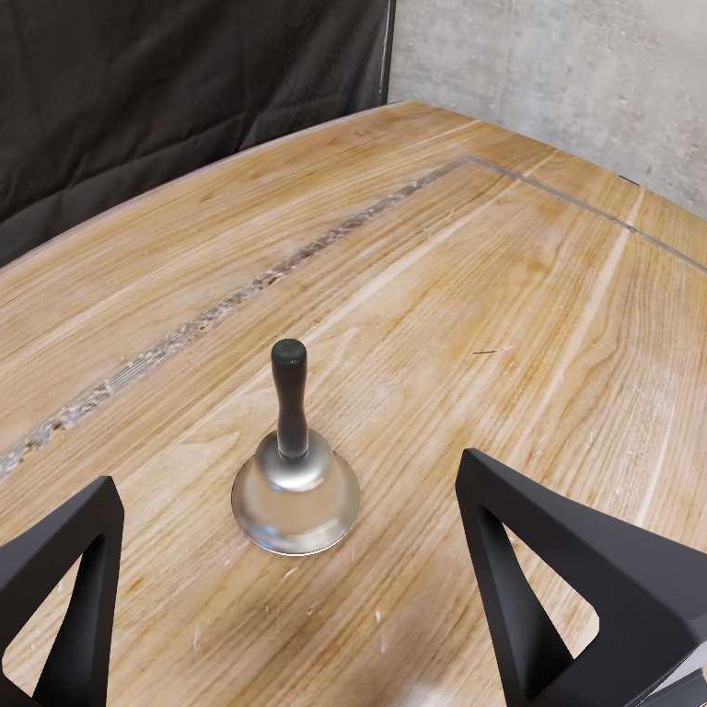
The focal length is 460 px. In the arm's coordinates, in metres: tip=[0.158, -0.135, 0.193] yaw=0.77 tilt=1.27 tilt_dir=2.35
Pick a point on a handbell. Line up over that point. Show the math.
Handbell: pixel (295, 513)
Where the gripper would land: (299, 610)
Error right in the picture ≈ 0.001 m
Error up in the picture ≈ 0.047 m
Picture right, in the arm's axes = (cos(yaw), sin(yaw)) = (cos(0.77), sin(0.77)) = (0.718, 0.696)
Picture up, in the arm's axes = (-sin(yaw), cos(yaw)) = (-0.696, 0.718)
Move = error right × picture right + error up × picture up = 0.001 × (0.718, 0.696) + 0.047 × (-0.696, 0.718) = (-0.032, 0.034) m
Target = tip + move = (0.158, -0.135) + (-0.032, 0.034) = (0.126, -0.101) m
Length of the move = √((-0.032)² + 0.034²) = 0.047 m
Lined up already (within 0.02 m)? 0.047 ≥ 0.02, so no
